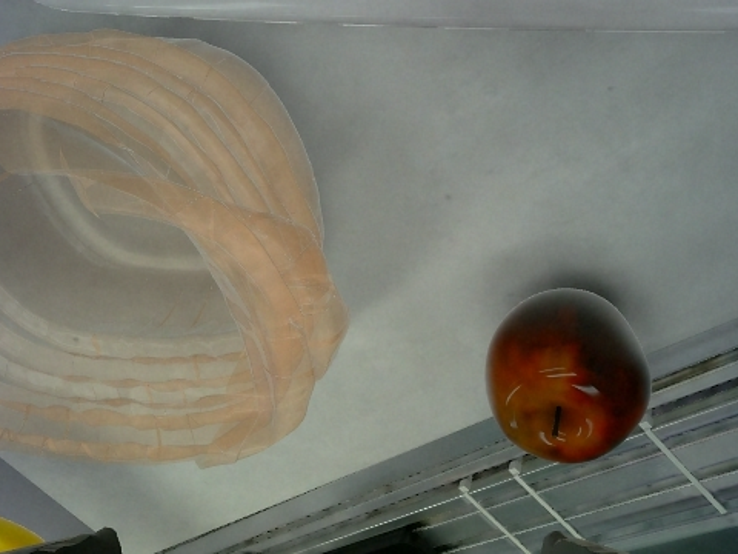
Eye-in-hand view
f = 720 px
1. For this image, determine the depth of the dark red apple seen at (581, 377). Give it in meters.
Roughly 0.31 meters
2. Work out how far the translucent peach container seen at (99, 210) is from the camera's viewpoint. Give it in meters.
Roughly 0.25 meters
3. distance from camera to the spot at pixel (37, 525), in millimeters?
Roughly 790 millimeters
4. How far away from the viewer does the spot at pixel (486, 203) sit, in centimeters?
Roughly 37 centimeters
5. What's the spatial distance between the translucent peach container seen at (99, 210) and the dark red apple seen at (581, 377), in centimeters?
Roughly 20 centimeters
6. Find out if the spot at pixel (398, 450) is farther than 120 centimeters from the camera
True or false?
False
